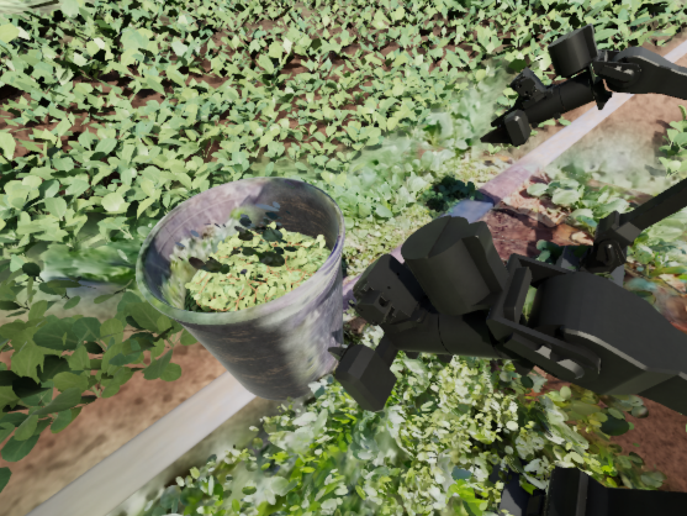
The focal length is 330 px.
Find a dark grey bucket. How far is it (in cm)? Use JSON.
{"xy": [233, 296], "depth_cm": 55.0}
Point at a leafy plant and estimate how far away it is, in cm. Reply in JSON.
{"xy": [438, 499], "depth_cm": 52.3}
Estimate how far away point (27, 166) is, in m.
1.308
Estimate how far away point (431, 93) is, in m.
1.755
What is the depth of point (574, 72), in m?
0.592
